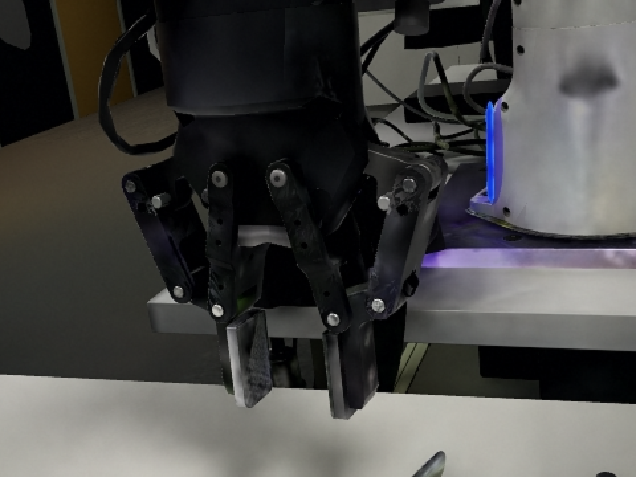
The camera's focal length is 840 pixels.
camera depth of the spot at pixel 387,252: 301 millimetres
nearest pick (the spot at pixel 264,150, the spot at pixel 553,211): The spot at pixel 264,150
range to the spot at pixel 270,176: 304 millimetres
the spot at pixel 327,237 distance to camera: 334 millimetres
